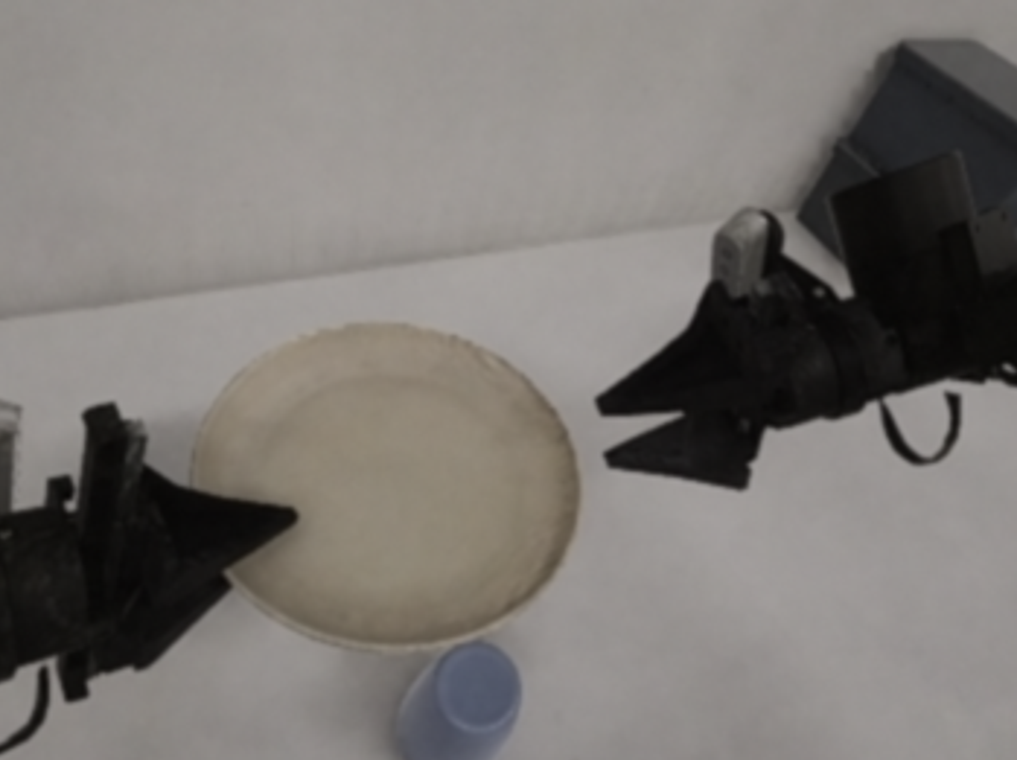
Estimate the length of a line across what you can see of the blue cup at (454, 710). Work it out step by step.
Physical size ≈ 7.2 cm
Opposite edges: (411, 689), (509, 738)
Apparent size = √((509 - 411)² + (738 - 689)²) = 110 px
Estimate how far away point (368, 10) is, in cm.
56.1
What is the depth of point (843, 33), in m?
0.808
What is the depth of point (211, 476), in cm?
33.4
